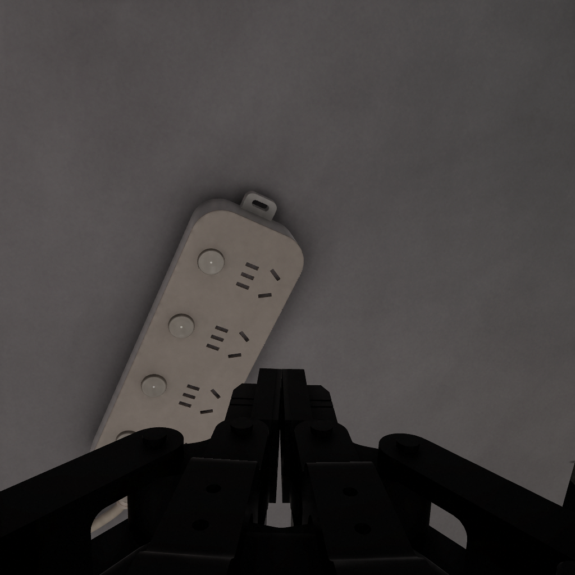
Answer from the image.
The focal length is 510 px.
- Estimate the camera's range to the white power cord at 114,511. Reply in plain English.
- The camera's distance to the white power cord at 114,511 comes out to 350 millimeters.
- Out of point 9,242 and point 4,503, which is closer in? Reply in plain English.
- Checking point 9,242 against point 4,503, the one with less depth is point 4,503.
- Estimate depth: point 208,245. Reply in plain English.
- The camera is separated from point 208,245 by 280 millimeters.
- How far is point 242,569 from me, looking through this camera? Reply in plain English.
- Judging by eye, point 242,569 is 74 millimeters from the camera.
